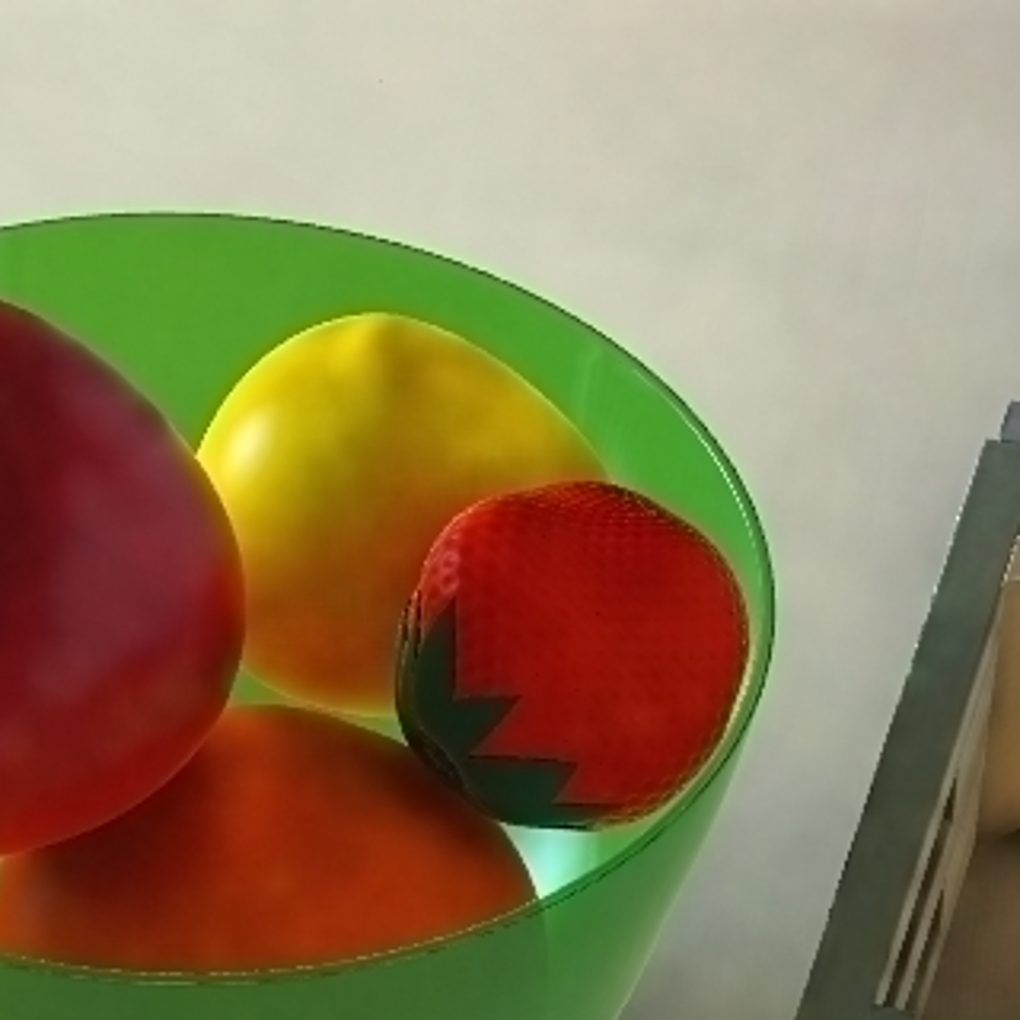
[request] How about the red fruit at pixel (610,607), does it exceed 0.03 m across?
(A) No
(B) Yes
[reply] B
